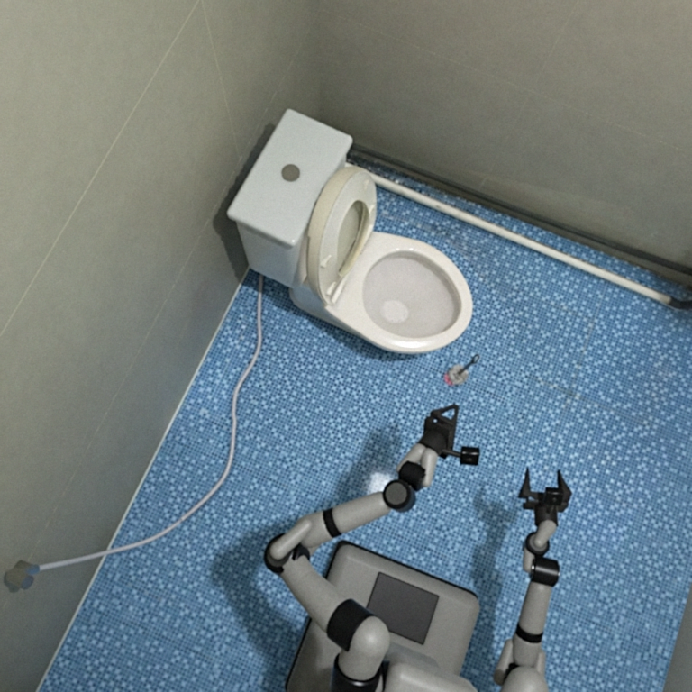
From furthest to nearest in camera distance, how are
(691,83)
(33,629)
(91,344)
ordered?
(33,629) → (691,83) → (91,344)

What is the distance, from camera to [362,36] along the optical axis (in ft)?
6.42

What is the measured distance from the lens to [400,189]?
94.65 inches

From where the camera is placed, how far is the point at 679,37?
1518 mm

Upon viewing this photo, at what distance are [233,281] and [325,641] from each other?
1.23 meters

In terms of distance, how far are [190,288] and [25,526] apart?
2.497ft

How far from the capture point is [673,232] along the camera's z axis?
2230mm

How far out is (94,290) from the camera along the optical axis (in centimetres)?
127.5

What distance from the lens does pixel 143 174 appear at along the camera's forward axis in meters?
1.28

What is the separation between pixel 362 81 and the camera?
2158 mm

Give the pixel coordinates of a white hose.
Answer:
(230, 456)

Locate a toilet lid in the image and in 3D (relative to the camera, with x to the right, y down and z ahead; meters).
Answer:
[316,223], at (-0.073, -0.303, 1.548)

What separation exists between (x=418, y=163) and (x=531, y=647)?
1746 mm

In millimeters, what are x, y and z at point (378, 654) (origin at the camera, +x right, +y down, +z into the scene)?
(62, 582, 1175)

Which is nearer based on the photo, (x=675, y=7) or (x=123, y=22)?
(x=123, y=22)

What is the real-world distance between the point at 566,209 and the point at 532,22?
859 mm

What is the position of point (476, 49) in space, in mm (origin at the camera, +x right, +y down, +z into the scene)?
(379, -865, 1815)

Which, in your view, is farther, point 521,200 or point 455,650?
point 521,200

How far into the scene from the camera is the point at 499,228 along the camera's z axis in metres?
2.38
